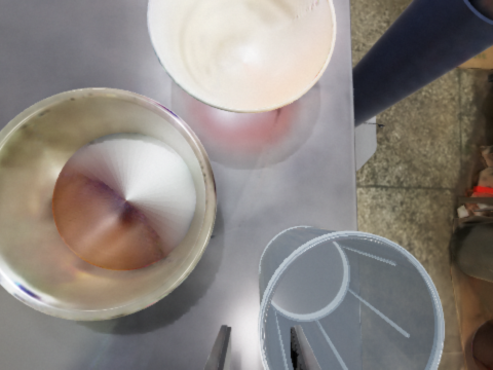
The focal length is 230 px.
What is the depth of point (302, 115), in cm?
33.6
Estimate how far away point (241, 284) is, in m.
0.315
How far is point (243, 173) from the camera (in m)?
0.324
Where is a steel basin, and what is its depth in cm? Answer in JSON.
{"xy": [43, 227], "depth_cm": 26.3}
